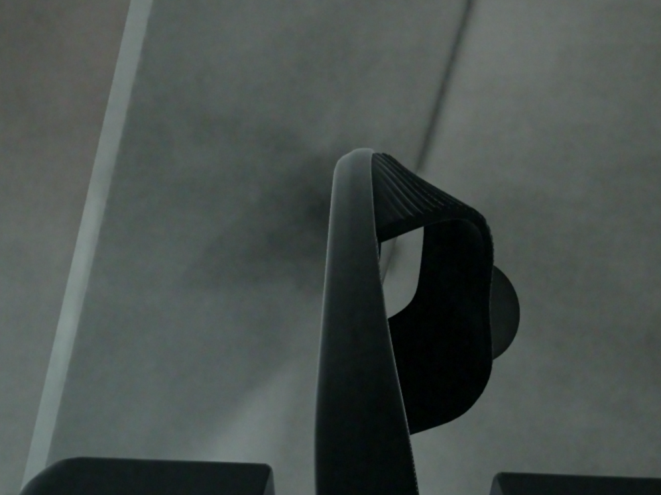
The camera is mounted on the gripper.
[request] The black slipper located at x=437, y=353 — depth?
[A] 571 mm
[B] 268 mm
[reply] [B]
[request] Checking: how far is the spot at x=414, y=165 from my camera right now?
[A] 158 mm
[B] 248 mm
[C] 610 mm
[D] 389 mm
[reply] [D]
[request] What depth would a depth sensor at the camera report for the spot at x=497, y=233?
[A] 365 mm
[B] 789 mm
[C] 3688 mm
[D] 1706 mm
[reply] [A]
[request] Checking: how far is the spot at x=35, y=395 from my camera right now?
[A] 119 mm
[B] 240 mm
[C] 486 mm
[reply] [C]
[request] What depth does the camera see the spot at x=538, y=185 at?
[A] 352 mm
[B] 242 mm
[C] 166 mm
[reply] [A]
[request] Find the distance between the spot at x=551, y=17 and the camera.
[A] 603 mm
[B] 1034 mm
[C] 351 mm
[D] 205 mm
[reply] [C]
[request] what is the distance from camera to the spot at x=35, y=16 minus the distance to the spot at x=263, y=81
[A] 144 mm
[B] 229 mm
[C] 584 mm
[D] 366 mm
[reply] [A]
